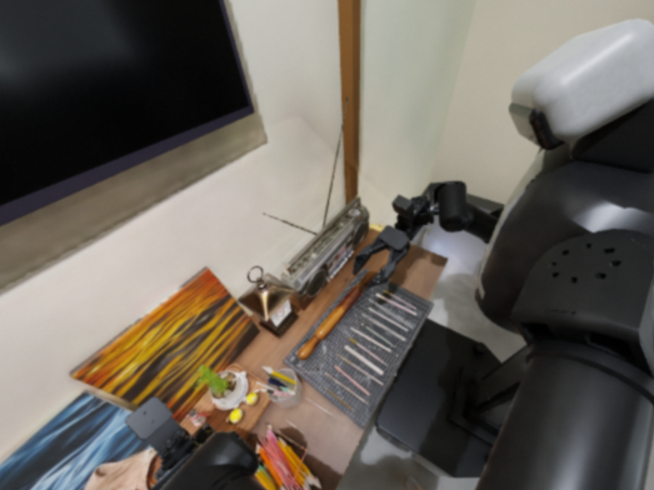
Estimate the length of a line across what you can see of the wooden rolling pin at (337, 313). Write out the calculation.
Actual size ≈ 39.3 cm
Edge pixels: (300, 359), (373, 271)
Size in the image = √((373 - 300)² + (359 - 271)²) = 114 px
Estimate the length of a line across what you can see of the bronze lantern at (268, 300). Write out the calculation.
Actual size ≈ 12.2 cm
Edge pixels: (258, 317), (282, 281)
Size in the image = √((282 - 258)² + (317 - 281)²) = 43 px
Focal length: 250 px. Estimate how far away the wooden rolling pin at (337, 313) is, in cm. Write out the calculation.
Depth = focal length × actual size / size in the image = 250 × 39.3 / 114 = 86.2 cm
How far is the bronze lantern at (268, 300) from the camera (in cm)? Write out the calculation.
Depth = focal length × actual size / size in the image = 250 × 12.2 / 43 = 70.9 cm
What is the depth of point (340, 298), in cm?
90.6
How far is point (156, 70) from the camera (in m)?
0.38
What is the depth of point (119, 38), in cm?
33.7
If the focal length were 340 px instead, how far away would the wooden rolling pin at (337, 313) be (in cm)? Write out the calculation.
Depth = focal length × actual size / size in the image = 340 × 39.3 / 114 = 117.2 cm
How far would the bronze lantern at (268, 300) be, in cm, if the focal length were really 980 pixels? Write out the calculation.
Depth = focal length × actual size / size in the image = 980 × 12.2 / 43 = 278.0 cm
